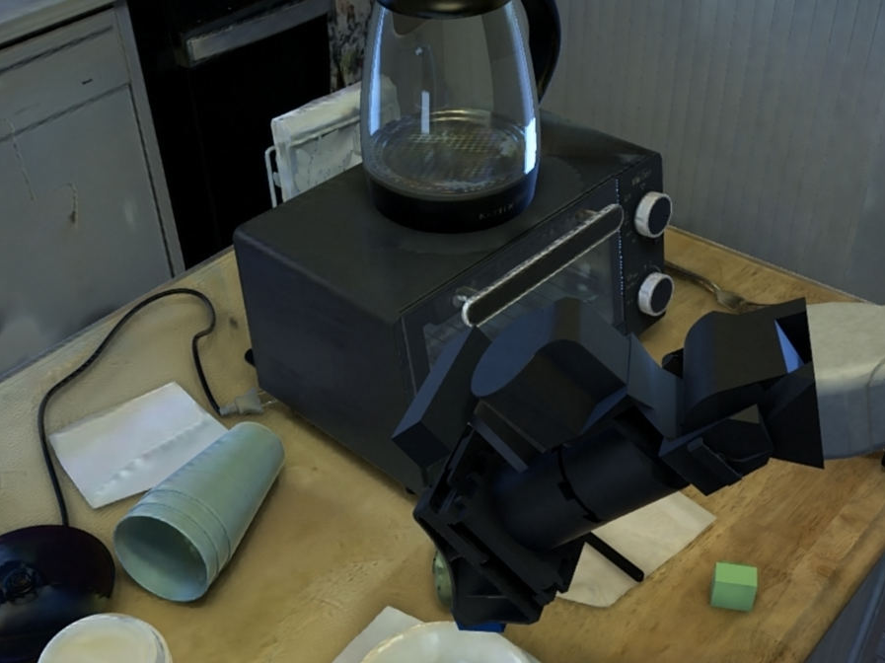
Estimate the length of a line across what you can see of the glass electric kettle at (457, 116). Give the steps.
True size ≈ 15.0 cm
Opposite edges: (360, 116), (539, 116)
Apparent size = 539 − 360 = 179 px
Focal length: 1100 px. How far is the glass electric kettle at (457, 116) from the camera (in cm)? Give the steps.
Depth = focal length × true size / apparent size = 1100 × 15.0 / 179 = 92.2 cm
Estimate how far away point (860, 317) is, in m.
0.526
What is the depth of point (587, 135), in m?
1.065
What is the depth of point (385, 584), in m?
0.912
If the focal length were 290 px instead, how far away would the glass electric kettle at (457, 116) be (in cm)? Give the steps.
Depth = focal length × true size / apparent size = 290 × 15.0 / 179 = 24.3 cm
